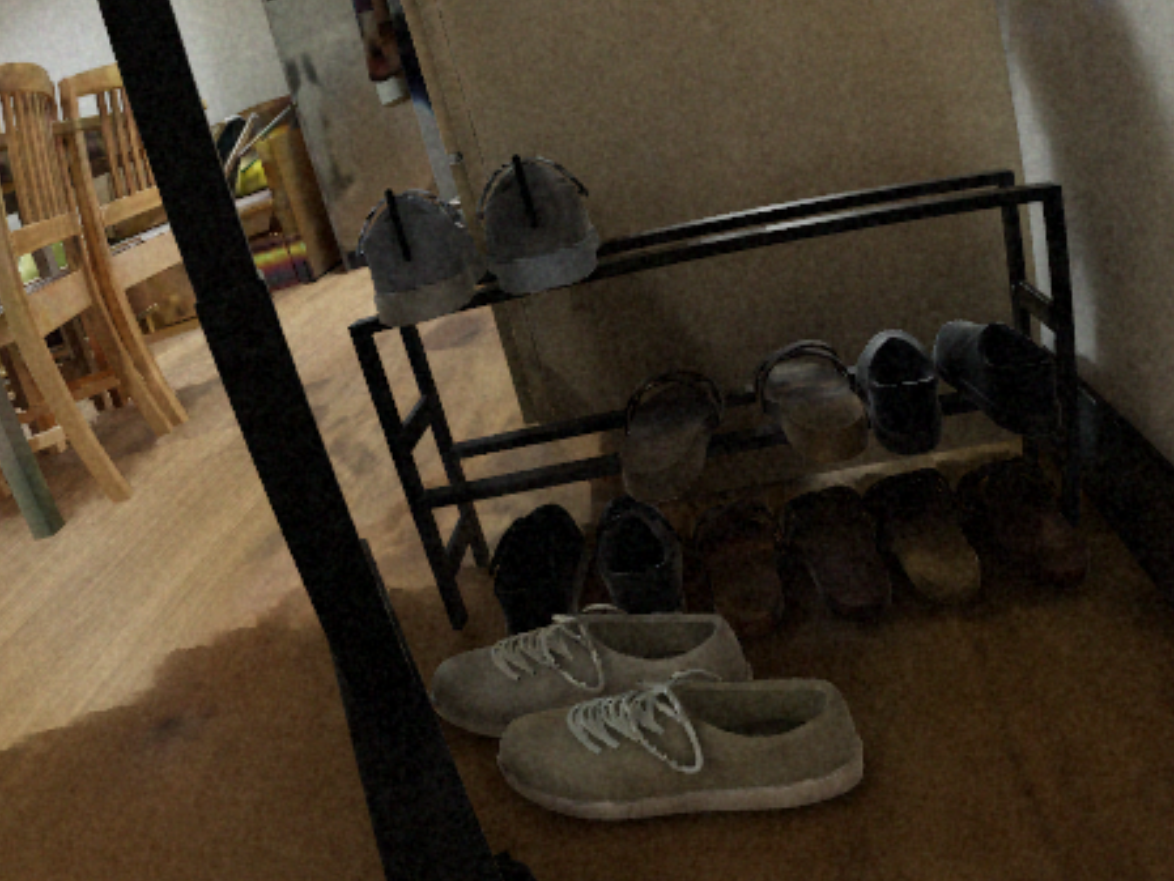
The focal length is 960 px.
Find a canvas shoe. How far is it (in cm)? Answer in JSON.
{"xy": [694, 762], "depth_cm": 62.2}
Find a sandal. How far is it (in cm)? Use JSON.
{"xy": [662, 440], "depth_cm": 81.0}
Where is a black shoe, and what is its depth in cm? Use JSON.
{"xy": [916, 416], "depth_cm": 69.3}
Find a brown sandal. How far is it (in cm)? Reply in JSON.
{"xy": [751, 592], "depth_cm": 85.1}
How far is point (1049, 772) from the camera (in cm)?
57.1
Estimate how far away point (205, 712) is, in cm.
94.1
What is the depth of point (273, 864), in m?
0.705
